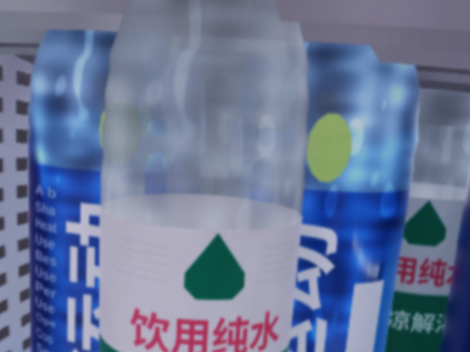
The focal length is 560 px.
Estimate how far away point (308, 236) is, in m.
0.191
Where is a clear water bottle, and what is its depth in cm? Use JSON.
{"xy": [189, 91], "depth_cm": 13.9}
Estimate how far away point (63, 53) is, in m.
0.192
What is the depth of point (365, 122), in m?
0.182
